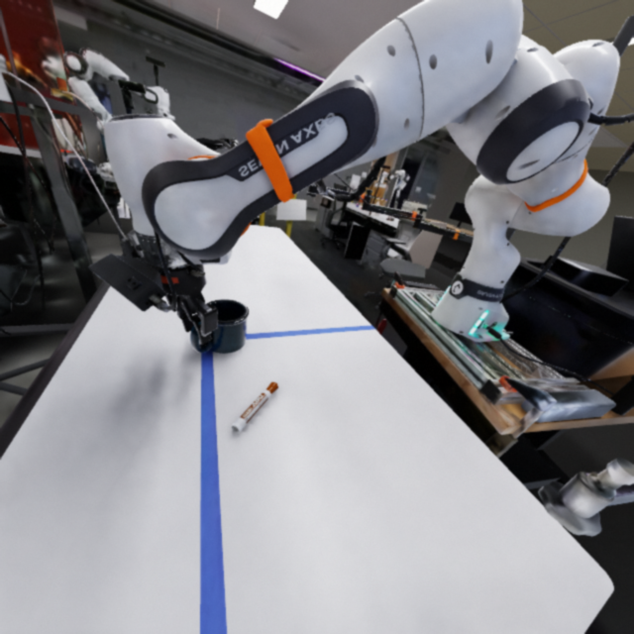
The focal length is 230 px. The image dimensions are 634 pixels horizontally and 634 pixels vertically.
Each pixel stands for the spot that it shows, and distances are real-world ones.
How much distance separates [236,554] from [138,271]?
38.3 cm

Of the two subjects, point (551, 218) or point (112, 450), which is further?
point (551, 218)

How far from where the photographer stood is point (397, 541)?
320mm

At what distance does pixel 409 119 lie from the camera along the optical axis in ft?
0.813

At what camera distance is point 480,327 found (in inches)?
25.12

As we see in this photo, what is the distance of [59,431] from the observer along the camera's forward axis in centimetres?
35.1

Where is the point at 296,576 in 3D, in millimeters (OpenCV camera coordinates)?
(-24, 304, 274)

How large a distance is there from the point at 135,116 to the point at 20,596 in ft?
1.652

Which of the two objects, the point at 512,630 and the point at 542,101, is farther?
the point at 512,630

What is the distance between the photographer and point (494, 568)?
12.46 inches

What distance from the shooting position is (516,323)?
74.2 cm

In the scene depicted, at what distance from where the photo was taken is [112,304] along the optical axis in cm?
62.1

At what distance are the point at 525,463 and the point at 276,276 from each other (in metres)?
1.421

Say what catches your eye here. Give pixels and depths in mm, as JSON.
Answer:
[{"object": "marker", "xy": [259, 400], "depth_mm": 441}]

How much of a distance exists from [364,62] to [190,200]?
20.8 centimetres

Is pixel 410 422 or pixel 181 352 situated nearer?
pixel 410 422

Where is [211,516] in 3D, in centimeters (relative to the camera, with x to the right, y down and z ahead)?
(-13.7, 25.9, 30.4)

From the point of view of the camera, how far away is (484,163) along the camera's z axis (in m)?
0.297
